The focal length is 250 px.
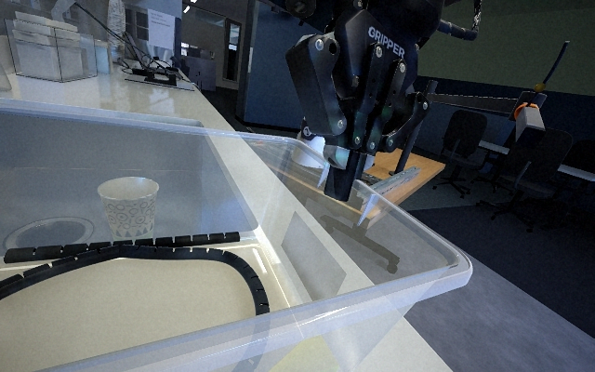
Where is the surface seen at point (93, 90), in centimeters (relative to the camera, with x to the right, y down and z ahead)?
(-64.9, -30.3, 78.9)

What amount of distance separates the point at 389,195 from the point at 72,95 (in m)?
0.994

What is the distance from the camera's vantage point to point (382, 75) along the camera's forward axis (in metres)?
0.173

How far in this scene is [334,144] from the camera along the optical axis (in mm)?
173

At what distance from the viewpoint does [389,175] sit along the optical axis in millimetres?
1092

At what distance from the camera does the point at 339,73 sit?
0.166 m

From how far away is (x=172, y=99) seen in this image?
929 millimetres

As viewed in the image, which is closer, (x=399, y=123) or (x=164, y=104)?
(x=399, y=123)

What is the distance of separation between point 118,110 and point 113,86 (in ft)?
1.266

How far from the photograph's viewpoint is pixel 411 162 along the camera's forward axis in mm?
1429

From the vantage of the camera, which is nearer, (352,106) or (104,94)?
(352,106)

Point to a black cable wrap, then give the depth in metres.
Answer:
(248, 275), 0.208 metres

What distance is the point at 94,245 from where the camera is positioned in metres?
0.200

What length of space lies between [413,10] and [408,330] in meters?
0.239

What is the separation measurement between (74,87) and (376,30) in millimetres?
979

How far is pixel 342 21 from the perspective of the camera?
0.151 meters

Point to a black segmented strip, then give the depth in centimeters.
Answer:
[24,257], 18.0 centimeters

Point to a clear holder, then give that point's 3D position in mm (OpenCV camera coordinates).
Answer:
(39,54), at (-783, -399, 753)

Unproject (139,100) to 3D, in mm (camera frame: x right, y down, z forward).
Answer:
(-506, -273, 797)

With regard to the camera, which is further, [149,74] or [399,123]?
[149,74]
